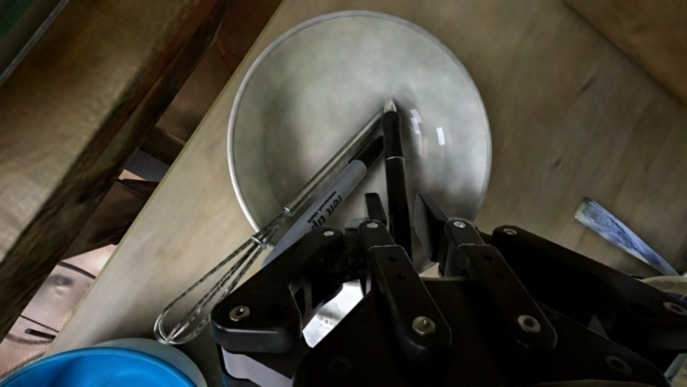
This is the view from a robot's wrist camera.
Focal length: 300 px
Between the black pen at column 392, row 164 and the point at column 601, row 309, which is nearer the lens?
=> point at column 601, row 309
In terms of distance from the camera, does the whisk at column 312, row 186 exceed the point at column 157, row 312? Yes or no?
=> no
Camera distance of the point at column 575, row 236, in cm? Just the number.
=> 24.5
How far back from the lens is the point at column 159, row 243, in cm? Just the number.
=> 18.2
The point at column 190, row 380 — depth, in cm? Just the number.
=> 14.9
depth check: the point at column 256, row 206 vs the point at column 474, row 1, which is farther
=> point at column 474, row 1
